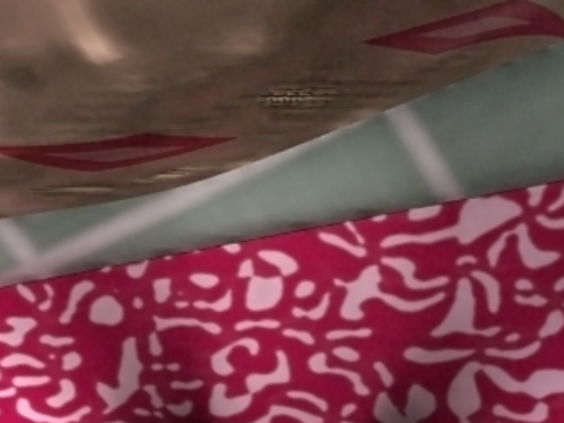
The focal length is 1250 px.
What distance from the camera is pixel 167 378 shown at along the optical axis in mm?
153

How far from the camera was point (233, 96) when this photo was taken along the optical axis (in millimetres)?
105

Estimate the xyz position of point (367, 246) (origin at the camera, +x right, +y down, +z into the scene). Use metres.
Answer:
(0.010, 0.004, 0.140)

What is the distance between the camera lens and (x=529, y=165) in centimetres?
13.5

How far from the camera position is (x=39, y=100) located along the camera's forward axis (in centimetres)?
9.8

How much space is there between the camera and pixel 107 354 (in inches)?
5.97

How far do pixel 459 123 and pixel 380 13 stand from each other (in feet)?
0.12

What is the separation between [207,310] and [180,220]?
0.039 ft

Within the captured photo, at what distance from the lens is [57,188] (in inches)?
4.85

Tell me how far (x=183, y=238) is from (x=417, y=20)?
0.05 meters

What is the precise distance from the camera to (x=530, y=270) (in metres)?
0.14

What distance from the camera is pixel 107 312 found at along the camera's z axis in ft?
0.48

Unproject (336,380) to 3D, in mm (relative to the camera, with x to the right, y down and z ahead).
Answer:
(7, 21, 151)

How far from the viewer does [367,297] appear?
144 mm

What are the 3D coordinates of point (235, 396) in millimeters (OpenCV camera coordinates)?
(-6, 23, 154)
